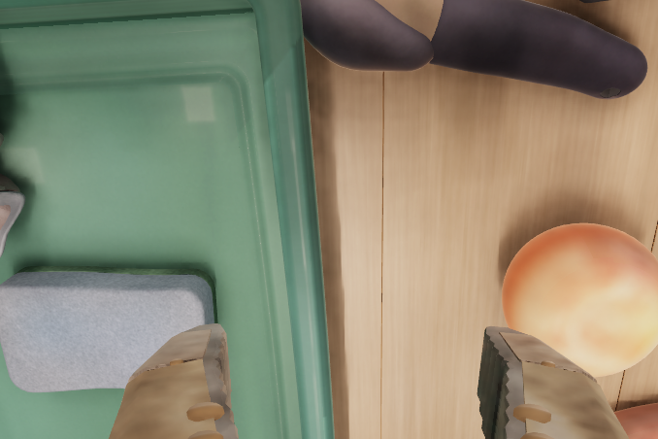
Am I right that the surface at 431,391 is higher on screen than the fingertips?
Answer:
No.
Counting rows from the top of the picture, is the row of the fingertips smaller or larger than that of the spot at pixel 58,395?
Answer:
The row number is smaller for the fingertips.
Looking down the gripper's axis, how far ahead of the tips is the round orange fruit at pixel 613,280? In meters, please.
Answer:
Roughly 0.064 meters ahead of the tips.
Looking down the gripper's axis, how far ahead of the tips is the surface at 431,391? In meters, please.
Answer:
Roughly 0.130 meters ahead of the tips.
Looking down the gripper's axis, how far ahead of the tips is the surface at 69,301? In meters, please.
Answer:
Roughly 0.102 meters ahead of the tips.
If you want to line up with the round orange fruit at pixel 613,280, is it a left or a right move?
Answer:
Right!
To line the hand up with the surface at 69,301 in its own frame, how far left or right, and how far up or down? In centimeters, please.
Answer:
The sideways and vertical offset from the gripper's axis to the surface at 69,301 is 14.3 centimeters left and 3.4 centimeters down.
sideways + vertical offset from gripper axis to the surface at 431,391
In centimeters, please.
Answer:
The gripper should go 5.2 centimeters right and 10.8 centimeters down.
